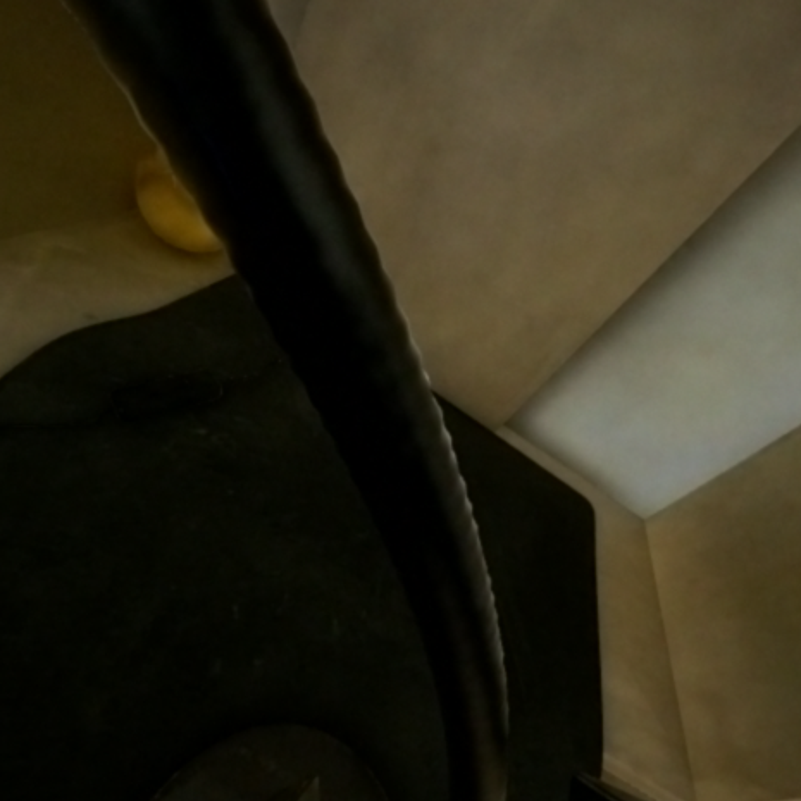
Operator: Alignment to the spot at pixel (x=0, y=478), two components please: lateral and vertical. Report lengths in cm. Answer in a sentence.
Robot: Before approaching the spot at pixel (x=0, y=478), the arm must first move 20.9cm left and 1.5cm up.
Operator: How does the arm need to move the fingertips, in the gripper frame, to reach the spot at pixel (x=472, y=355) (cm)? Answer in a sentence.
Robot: To bring the fingertips to the spot at pixel (x=472, y=355), the gripper must move 5.2cm right, 5.6cm up and 33.2cm forward.
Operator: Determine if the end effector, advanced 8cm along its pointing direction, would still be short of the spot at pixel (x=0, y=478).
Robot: Yes
